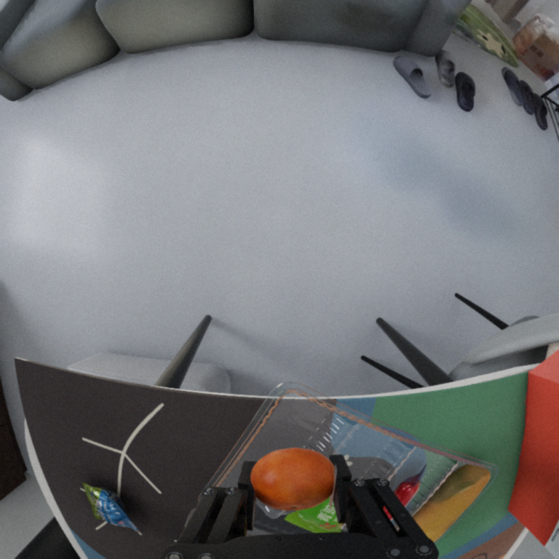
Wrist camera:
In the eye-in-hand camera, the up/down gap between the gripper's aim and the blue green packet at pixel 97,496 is 7.2 cm down.
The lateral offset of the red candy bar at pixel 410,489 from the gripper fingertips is 8.1 cm to the right.
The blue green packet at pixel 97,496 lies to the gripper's left.
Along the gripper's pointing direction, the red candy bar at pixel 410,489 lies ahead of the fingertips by 1.4 cm.
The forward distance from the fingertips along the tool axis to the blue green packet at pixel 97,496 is 1.7 cm.
